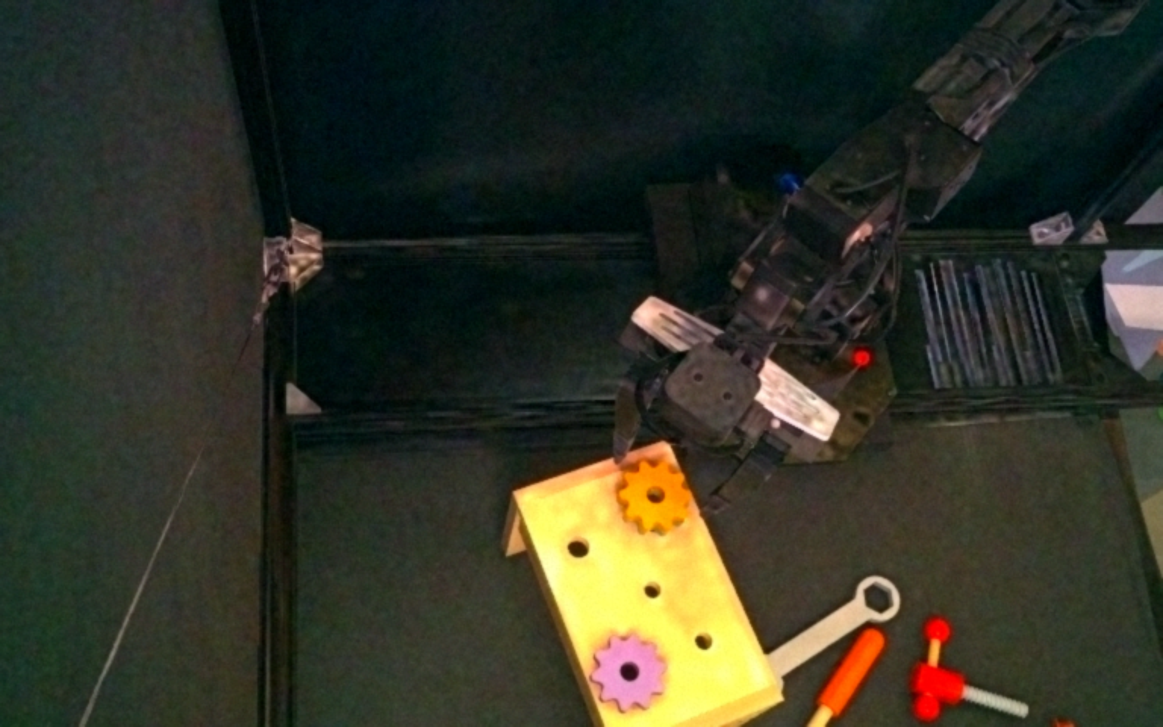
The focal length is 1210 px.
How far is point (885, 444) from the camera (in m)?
1.05
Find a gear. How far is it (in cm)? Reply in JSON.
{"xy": [662, 515], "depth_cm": 87.2}
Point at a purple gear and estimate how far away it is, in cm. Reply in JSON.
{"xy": [647, 680], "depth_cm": 82.9}
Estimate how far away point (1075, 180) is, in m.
1.16
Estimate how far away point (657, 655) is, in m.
0.85
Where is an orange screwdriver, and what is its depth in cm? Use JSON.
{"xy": [857, 659], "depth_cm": 97.4}
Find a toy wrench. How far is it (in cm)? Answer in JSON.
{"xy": [803, 652], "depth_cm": 98.1}
